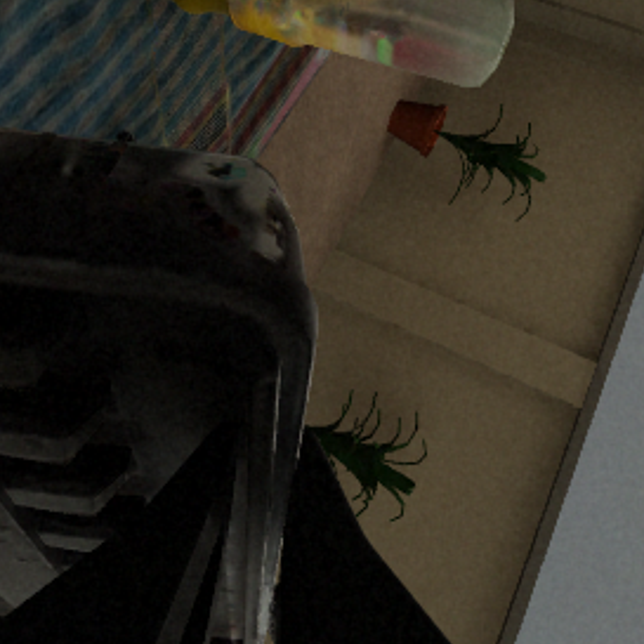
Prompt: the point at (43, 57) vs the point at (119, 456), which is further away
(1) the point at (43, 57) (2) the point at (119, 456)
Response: (1)

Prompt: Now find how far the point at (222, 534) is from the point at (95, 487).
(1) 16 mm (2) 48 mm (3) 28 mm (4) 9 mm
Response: (3)

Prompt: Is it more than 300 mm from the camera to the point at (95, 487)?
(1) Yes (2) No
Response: (2)

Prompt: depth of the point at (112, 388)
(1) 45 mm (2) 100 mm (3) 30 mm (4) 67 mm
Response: (2)

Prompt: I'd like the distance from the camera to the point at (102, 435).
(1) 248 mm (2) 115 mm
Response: (2)

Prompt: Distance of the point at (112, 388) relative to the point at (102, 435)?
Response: 18 mm

